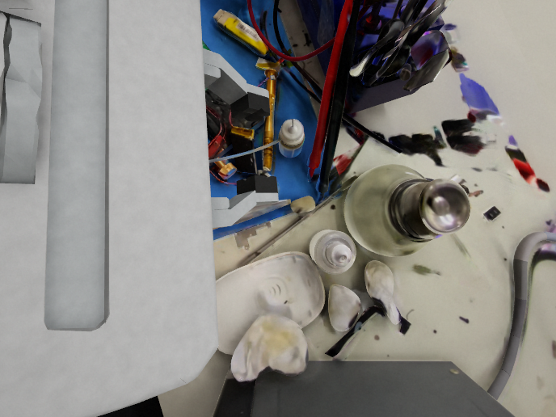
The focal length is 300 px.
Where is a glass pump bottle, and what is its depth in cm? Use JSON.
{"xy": [375, 195], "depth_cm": 23.6}
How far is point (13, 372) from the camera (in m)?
0.079
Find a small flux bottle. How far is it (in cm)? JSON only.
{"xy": [288, 152], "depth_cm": 26.1}
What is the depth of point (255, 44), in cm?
28.7
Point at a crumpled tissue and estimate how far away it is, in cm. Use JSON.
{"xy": [267, 336], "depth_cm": 23.6}
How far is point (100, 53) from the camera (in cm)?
11.1
